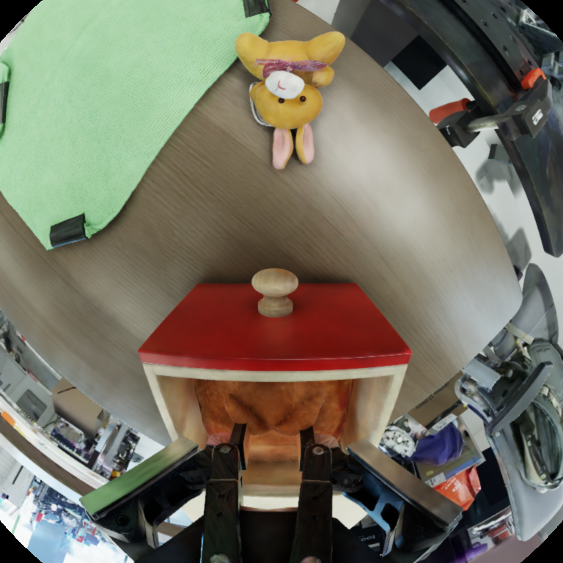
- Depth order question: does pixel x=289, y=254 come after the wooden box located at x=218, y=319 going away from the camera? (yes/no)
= Yes.
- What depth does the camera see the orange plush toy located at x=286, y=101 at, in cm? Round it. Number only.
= 11
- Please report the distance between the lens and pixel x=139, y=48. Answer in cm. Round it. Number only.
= 10
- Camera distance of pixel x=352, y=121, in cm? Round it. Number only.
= 13
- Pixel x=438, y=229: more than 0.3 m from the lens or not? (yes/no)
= No.
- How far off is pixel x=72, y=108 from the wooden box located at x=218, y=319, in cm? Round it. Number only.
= 20
